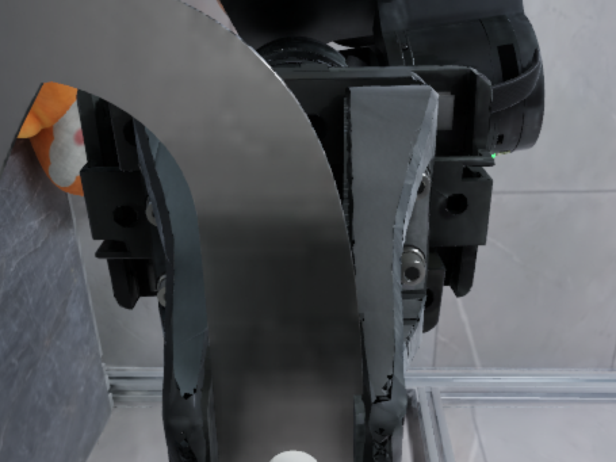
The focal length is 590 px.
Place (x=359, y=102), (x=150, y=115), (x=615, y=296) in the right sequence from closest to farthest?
(x=150, y=115) < (x=359, y=102) < (x=615, y=296)

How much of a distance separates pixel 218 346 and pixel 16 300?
54.6 centimetres

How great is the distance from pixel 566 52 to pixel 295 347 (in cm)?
67.6

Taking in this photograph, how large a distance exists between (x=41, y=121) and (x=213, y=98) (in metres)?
0.522

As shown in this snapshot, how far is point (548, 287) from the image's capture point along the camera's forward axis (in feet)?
2.512

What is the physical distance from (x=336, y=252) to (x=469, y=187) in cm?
9.0

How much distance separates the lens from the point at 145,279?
173 millimetres

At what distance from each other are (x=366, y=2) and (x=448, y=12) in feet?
0.104

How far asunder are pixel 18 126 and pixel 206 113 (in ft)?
0.064

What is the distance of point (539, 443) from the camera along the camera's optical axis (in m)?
0.734

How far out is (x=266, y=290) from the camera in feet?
0.228

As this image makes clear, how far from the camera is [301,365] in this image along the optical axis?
0.074 metres

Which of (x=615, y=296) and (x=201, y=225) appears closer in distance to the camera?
(x=201, y=225)

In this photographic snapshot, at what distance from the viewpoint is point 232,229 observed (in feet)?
0.218

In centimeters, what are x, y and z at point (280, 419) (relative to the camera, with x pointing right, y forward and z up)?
(-0.3, 7.7, -2.4)

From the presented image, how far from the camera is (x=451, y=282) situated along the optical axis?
0.178 metres

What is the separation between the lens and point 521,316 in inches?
30.93

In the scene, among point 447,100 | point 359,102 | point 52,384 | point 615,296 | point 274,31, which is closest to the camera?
point 359,102

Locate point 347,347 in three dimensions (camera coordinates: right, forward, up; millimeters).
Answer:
(5, 72, -14)

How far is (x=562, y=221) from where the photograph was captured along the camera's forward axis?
72.6cm

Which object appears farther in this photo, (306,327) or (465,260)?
(465,260)

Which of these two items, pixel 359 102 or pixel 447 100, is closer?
pixel 359 102

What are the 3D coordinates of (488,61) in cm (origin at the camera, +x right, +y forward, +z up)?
(6.5, 20.9, 6.1)
